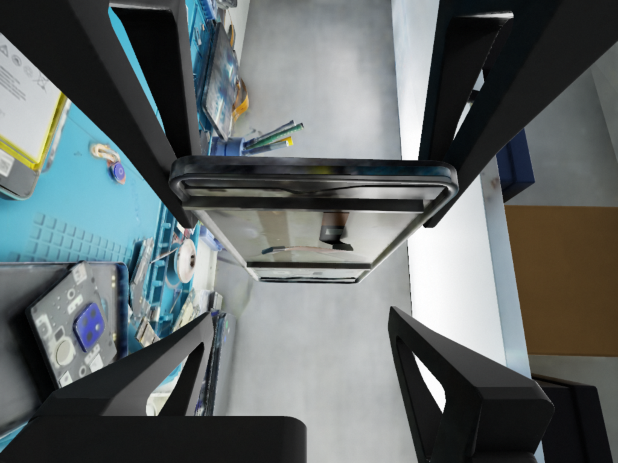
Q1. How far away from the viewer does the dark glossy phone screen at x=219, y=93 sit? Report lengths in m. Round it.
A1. about 0.43 metres

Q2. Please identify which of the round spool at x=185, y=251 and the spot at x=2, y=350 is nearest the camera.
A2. the spot at x=2, y=350

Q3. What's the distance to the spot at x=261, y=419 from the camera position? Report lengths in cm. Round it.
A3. about 8 centimetres

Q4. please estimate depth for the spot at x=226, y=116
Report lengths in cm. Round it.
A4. about 45 centimetres

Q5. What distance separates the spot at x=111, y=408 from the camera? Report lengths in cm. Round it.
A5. about 8 centimetres

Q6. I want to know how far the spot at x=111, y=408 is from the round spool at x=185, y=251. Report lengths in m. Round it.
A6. about 0.26 metres

